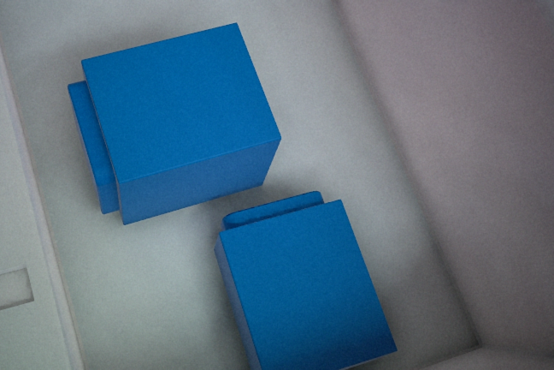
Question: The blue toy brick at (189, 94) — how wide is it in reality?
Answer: ~4.4 centimeters

